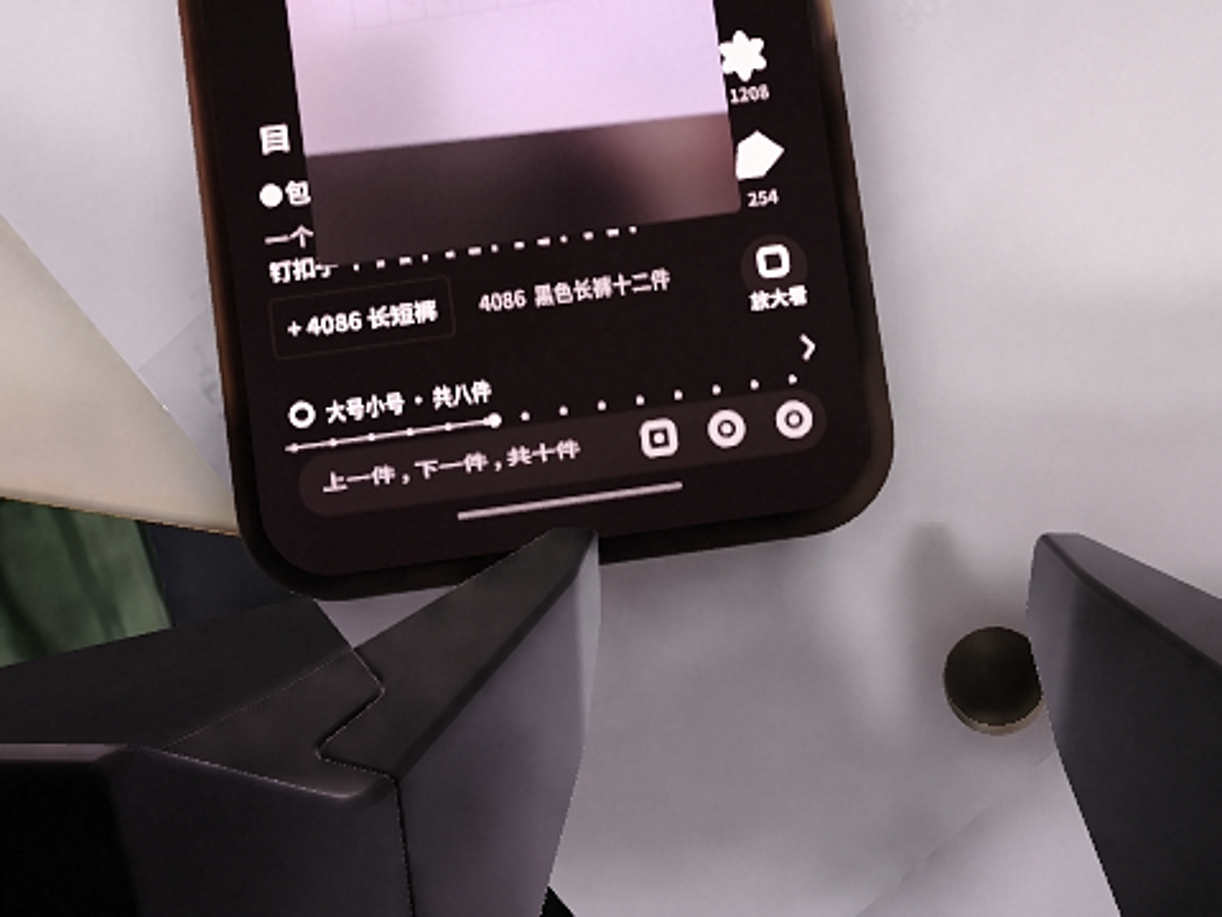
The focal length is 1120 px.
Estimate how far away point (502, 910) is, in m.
0.08
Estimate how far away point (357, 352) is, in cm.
14.0
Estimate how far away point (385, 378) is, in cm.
14.0
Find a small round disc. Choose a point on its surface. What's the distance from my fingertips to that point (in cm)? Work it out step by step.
Where the fingertips would meet: pixel (814, 582), depth ≈ 11.3 cm
Small round disc: pixel (1009, 696), depth ≈ 14.6 cm
Forward = object depth − fingertip depth = 14.6 − 11.3 = 3.3 cm
Right of the fingertips ≈ 2.7 cm
Down from the fingertips ≈ 1.9 cm
Straight-line distance = √(forward² + right² + down²) = √(3.3² + 2.7² + 1.9²) = 4.7 cm
